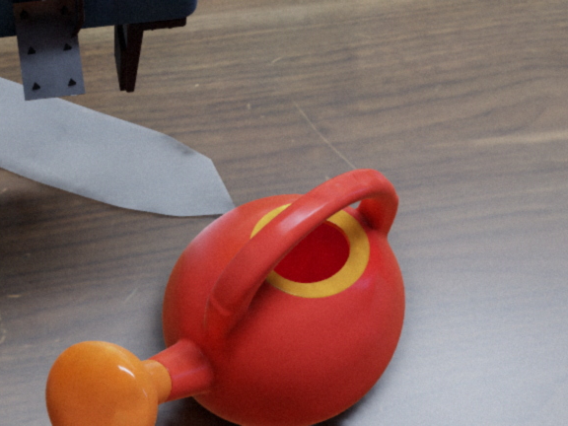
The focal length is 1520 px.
The spot at pixel (446, 180) lies at roughly 88.9cm from the camera.
The depth at the spot at pixel (82, 276) is 84.8cm.
The distance between the lens and the spot at pixel (271, 67) is 91.4cm.
Looking through the camera, the spot at pixel (230, 98) is about 90.3cm away.
